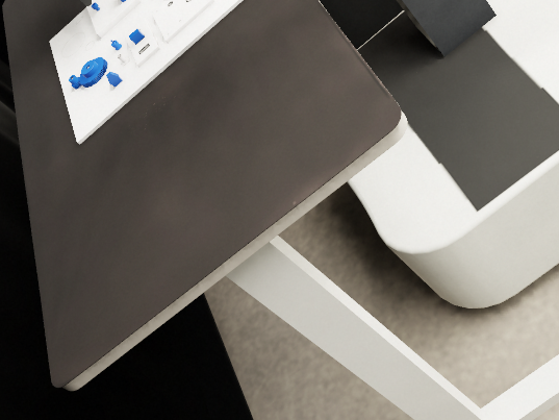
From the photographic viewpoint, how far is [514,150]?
1.707 metres

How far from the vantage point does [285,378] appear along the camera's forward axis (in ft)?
7.009

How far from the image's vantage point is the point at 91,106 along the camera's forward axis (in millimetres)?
1536

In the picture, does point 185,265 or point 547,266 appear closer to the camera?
point 185,265

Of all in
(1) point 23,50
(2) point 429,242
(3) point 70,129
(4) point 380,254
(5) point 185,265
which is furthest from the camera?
(4) point 380,254

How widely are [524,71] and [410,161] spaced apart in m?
0.288

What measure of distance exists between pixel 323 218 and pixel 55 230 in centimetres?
103.9

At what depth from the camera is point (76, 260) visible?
1332 millimetres

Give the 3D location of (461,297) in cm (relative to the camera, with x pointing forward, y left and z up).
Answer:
(185.4, -37.2, -17.7)

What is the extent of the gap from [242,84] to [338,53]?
170mm

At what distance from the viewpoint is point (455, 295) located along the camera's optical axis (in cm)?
185.3

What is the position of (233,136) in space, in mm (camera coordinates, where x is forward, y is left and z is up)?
(1264, 66, 106)

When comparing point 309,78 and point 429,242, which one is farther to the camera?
point 429,242

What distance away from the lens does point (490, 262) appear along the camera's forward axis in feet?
5.756

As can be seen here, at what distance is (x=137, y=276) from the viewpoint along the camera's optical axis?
122.6cm

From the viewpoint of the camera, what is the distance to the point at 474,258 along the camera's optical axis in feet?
5.701

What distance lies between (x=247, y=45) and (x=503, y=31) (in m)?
0.744

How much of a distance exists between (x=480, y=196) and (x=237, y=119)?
60.9 centimetres

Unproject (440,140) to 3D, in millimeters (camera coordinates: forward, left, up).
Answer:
(1827, -330, 144)

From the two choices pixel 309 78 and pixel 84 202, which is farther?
pixel 84 202

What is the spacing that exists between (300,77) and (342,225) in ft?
3.503

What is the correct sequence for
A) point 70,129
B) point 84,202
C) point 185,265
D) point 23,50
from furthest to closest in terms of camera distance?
point 23,50
point 70,129
point 84,202
point 185,265

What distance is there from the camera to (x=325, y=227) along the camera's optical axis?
2312 millimetres
